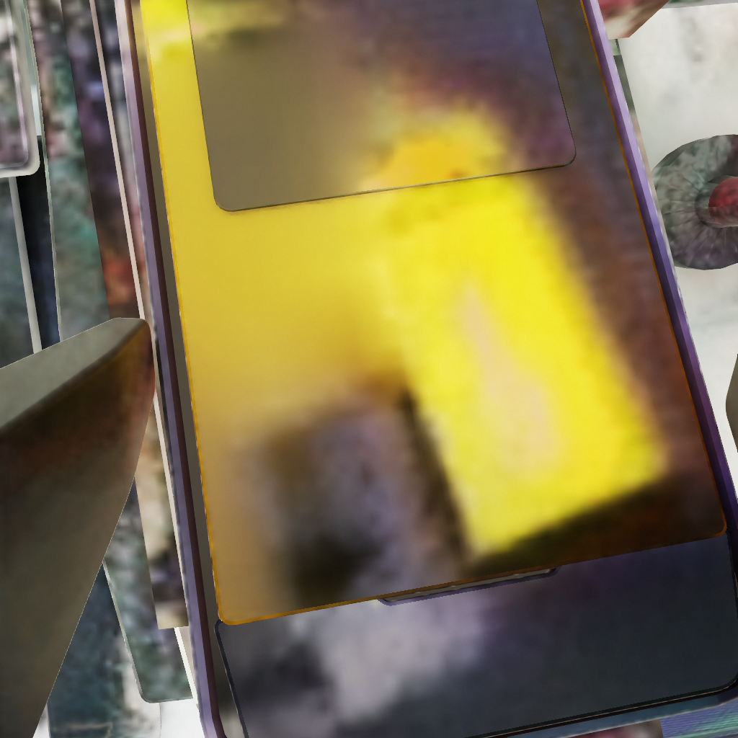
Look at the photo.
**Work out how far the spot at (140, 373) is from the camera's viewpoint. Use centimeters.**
10.6 centimeters

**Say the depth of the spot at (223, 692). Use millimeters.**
103 millimeters

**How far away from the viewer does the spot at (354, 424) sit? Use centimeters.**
10.8 centimeters

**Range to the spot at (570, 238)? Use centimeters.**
11.6 centimeters

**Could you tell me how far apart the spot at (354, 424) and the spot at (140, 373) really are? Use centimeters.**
2.7 centimeters

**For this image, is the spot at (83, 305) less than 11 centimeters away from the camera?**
No

